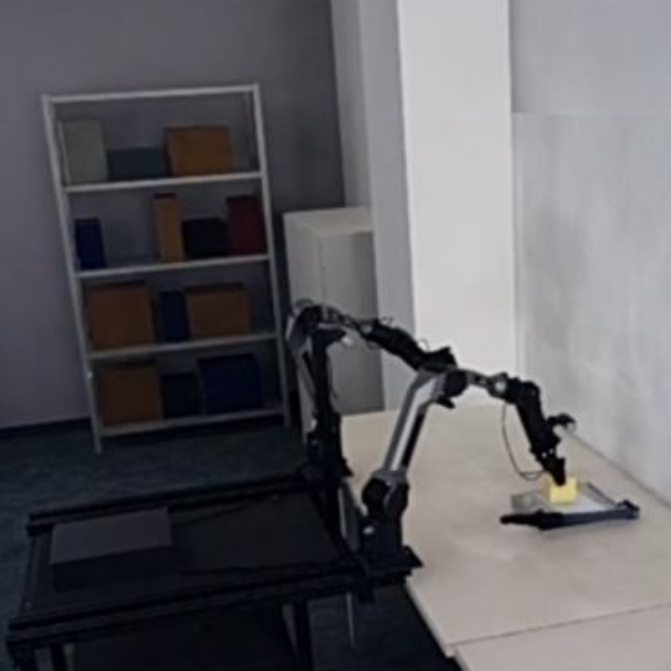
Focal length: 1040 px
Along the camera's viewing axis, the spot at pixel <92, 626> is 7 feet out.
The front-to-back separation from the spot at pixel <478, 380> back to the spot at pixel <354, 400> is 7 feet.
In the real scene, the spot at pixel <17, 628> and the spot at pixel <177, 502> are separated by 2 feet, point to point.
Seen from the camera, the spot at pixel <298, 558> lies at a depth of 8 feet.
